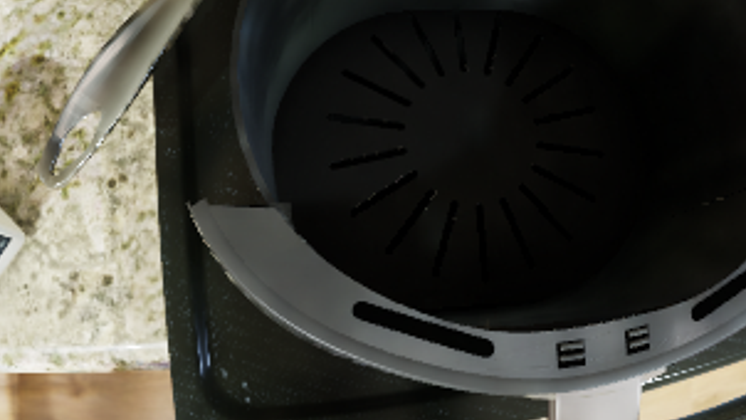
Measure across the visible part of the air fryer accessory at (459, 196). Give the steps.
Real size ≈ 13.0 cm
Endpoints: (459, 54), (459, 306)
Size in pixels = 306 - 54 = 252 px
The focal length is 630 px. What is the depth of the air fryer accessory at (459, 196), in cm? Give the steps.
Depth = focal length * real size / size in pixels = 630 * 13.0 / 252 = 32.5 cm
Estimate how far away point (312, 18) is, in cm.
29.3
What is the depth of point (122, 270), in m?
0.376
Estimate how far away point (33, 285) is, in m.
0.373
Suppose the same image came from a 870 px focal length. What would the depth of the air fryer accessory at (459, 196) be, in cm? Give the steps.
Depth = focal length * real size / size in pixels = 870 * 13.0 / 252 = 44.9 cm
